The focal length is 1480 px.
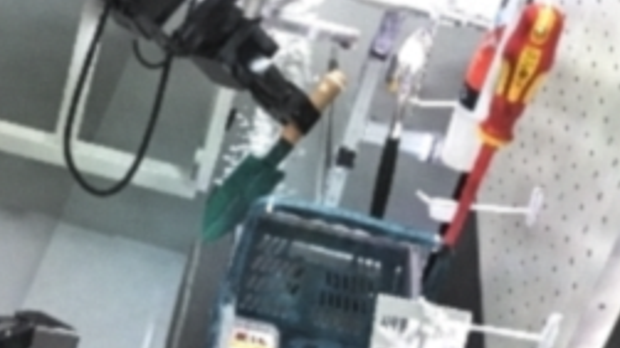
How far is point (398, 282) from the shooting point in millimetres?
1607

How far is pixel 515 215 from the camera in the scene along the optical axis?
1.286m

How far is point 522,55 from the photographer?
95.0 centimetres

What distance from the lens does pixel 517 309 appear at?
47.03 inches

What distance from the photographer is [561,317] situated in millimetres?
1064

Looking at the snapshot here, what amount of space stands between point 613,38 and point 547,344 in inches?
9.25

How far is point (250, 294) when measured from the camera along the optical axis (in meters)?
1.703

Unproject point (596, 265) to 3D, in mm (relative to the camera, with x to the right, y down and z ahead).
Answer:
(195, 62, 1012)

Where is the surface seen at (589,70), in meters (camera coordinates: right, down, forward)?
(0.217, -0.080, 1.162)

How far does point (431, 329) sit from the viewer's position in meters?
1.082

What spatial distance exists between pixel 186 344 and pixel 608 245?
2.303 feet

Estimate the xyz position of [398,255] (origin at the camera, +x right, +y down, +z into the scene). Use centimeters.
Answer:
(9.6, 8.8, 159.8)

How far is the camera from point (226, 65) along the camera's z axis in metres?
1.405

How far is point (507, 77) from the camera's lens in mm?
963
